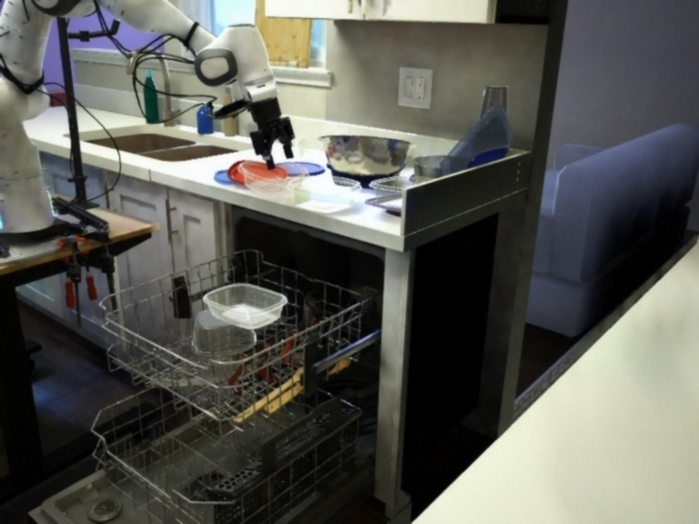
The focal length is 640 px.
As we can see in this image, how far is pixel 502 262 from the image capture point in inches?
81.31

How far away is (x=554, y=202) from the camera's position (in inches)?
111.15

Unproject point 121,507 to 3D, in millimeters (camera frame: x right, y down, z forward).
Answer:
(-594, 639, 1670)

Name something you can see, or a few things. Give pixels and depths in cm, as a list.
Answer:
- clear container (341, 198): 163.3 cm
- clear lunch box (256, 315): 158.6 cm
- cutlery basket (268, 447): 145.0 cm
- dishwasher rack (145, 445): 181.2 cm
- large silver mixing bowl (346, 149): 175.7 cm

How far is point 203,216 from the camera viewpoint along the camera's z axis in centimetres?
197.0

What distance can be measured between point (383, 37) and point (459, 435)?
140.1cm

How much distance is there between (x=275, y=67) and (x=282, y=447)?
1.479 meters

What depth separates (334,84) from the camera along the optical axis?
7.599ft

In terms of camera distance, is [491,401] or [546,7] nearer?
[546,7]

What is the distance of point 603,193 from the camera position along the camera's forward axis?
8.820 feet

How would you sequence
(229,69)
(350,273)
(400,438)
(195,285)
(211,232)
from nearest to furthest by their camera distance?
(229,69)
(400,438)
(211,232)
(195,285)
(350,273)

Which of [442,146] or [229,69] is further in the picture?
[442,146]

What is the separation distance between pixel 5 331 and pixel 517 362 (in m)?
1.598

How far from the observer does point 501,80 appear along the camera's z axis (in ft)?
6.263

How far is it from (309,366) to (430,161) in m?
0.740

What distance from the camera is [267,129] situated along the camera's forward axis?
1.592m

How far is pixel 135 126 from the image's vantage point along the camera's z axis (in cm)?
286.5

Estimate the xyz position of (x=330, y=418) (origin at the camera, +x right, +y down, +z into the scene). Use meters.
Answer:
(-0.047, 0.397, 1.622)
